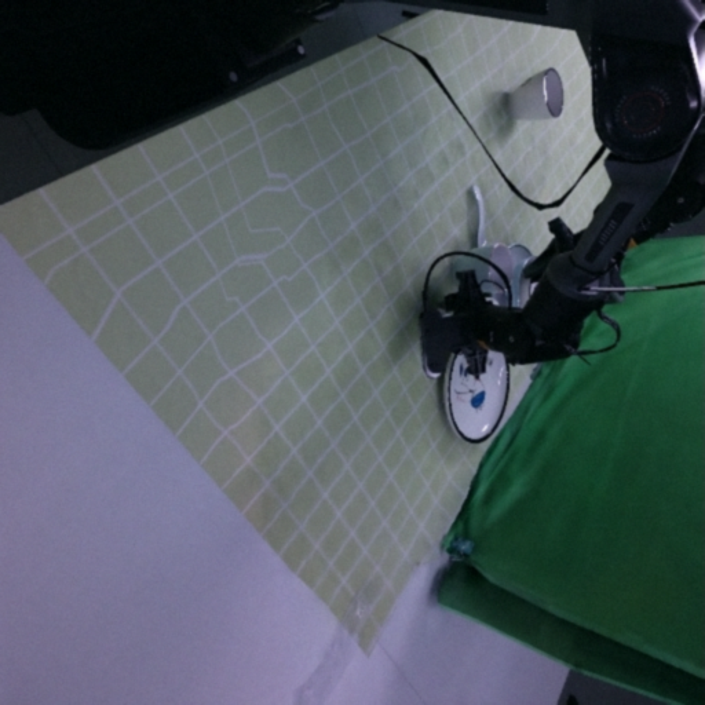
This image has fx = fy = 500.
Checking the white cup at (540,102) against the surface at (243,387), the one with less depth is the surface at (243,387).
Looking through the camera, the surface at (562,395) is about 934 millimeters away.
The surface at (59,545) appears at a camera distance of 406 millimeters.
Looking at the surface at (526,478) and the surface at (233,691), the camera sits closer to the surface at (233,691).
In camera coordinates, the surface at (702,17) has a depth of 317 millimeters.
The depth of the surface at (236,486) is 519 millimeters.
